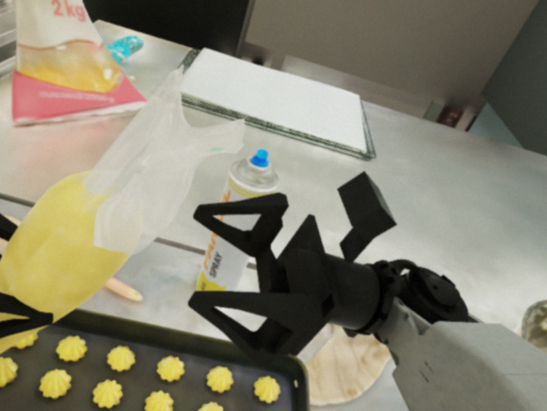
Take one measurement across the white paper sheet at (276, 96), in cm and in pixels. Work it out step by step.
True size: about 54.4 cm
Edge pixels: (188, 68), (362, 123)
Size in pixels = sqrt((362 - 188)^2 + (123 - 68)^2) = 182 px
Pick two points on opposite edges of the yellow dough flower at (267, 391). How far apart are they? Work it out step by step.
True size: about 3.2 cm
Edge pixels: (267, 376), (267, 402)
Size in pixels = 402 - 376 = 26 px
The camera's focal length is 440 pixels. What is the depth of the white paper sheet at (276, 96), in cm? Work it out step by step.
Depth = focal length * true size / size in pixels = 440 * 54.4 / 182 = 131.5 cm
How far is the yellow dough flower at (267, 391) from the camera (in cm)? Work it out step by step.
Depth = focal length * true size / size in pixels = 440 * 3.2 / 26 = 54.2 cm
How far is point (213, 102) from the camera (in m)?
1.185
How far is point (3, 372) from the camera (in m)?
0.500
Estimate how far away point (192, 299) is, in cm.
30.6
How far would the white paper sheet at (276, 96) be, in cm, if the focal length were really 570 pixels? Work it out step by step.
Depth = focal length * true size / size in pixels = 570 * 54.4 / 182 = 170.4 cm
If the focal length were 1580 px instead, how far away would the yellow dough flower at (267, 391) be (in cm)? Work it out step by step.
Depth = focal length * true size / size in pixels = 1580 * 3.2 / 26 = 194.5 cm
